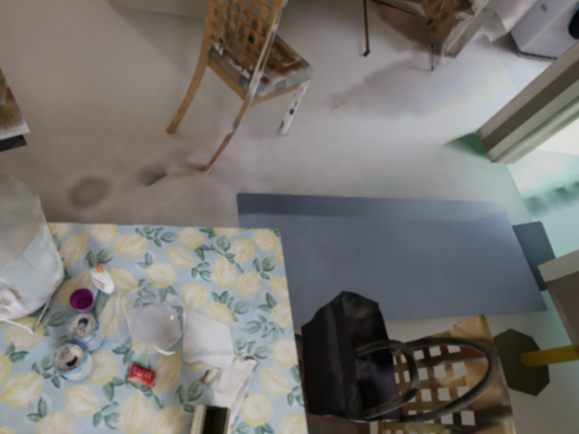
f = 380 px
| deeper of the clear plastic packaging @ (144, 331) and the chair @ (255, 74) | the chair |
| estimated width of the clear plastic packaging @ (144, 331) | 0.172 m |
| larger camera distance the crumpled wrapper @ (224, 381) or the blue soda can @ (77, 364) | the crumpled wrapper |
